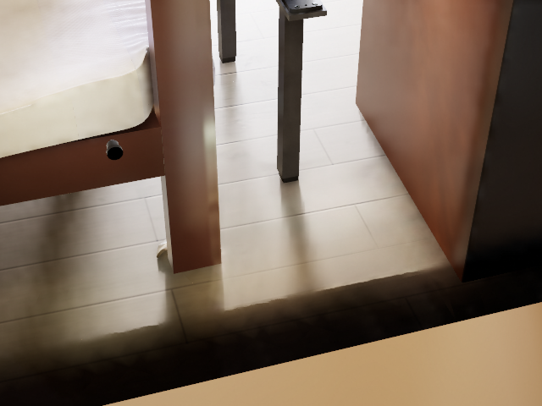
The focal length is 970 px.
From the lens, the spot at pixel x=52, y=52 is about 1.8 meters away.
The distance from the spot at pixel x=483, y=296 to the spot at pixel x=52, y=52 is 1.0 meters.
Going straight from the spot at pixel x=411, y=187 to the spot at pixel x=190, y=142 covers 0.6 meters.
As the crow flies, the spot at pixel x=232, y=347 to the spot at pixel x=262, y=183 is 0.5 meters.
